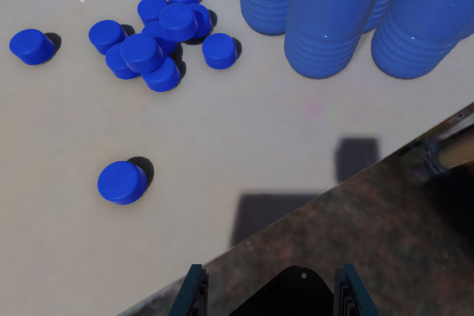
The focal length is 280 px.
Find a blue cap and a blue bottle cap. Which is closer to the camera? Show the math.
Blue cap: pixel (30, 54), depth ≈ 23.7 cm
Blue bottle cap: pixel (124, 187), depth ≈ 19.1 cm
Comparison: 19.1 < 23.7
Closer to the camera: blue bottle cap
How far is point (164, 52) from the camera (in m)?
0.247
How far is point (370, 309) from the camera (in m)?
0.093
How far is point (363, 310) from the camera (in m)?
0.092
